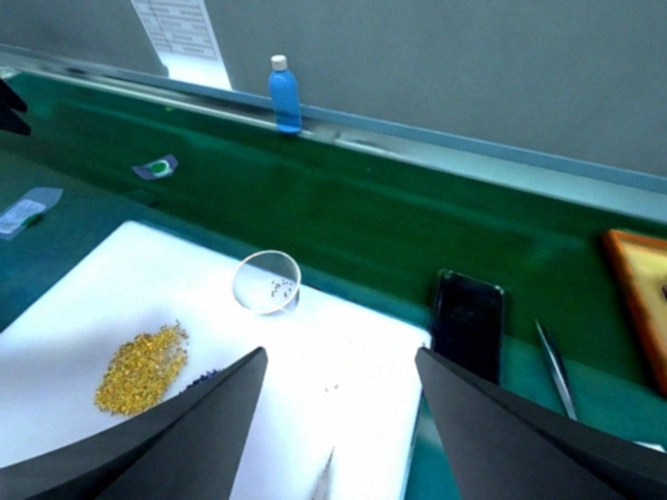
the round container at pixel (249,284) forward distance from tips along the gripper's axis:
13.7cm.
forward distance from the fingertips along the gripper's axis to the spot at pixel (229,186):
35.2cm.
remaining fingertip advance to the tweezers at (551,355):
7.7cm.
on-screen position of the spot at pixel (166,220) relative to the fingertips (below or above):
Above.
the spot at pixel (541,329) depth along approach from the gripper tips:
10.9cm.
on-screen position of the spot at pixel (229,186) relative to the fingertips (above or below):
Above.
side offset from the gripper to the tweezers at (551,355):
Right: 23.3cm.
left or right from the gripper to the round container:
Left.
